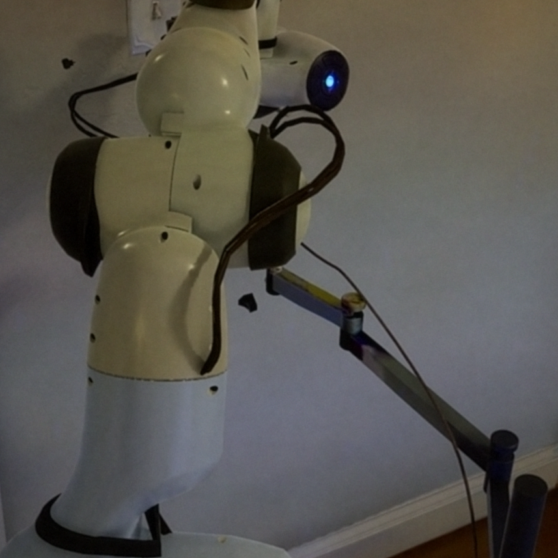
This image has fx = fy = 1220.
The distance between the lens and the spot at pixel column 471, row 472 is 8.8 feet.
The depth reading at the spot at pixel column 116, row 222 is 3.2 feet.
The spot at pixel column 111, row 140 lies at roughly 3.3 feet from the camera.
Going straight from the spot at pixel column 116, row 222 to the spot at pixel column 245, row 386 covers 4.1 feet.
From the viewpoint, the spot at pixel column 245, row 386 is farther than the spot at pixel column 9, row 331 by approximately 1.1 feet.
